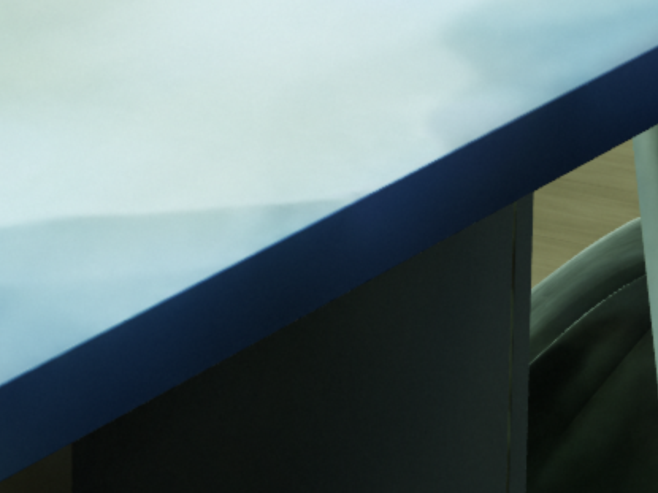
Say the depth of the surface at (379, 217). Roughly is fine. 5 ft
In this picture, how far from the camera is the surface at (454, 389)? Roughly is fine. 7 ft
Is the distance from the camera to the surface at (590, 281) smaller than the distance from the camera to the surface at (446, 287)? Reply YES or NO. NO
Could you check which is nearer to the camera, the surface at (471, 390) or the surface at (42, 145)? the surface at (42, 145)
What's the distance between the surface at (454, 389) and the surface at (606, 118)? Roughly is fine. 1 ft
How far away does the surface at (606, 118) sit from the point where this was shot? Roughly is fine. 6 ft
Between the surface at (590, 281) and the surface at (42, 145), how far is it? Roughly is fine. 3 ft
